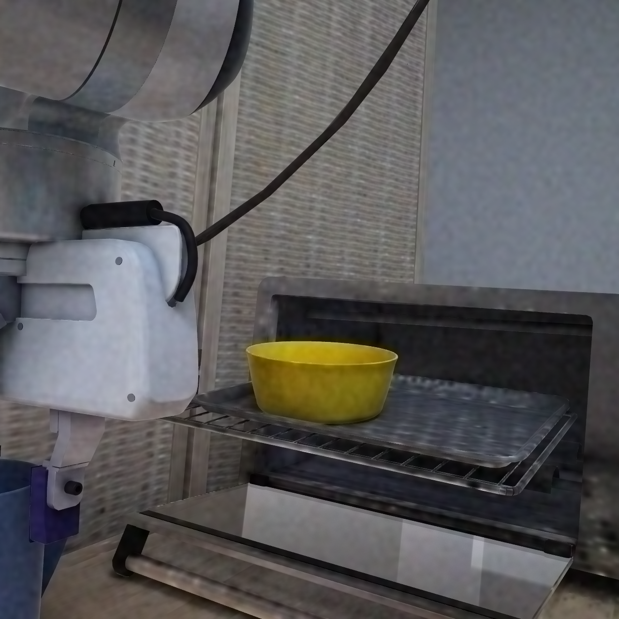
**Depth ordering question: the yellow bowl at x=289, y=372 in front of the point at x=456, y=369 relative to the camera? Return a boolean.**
True

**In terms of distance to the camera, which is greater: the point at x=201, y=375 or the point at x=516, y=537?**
point at x=201, y=375

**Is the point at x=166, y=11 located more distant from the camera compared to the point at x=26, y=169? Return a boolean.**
False

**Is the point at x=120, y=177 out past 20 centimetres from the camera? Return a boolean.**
True

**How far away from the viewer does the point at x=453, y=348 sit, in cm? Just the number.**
79.4

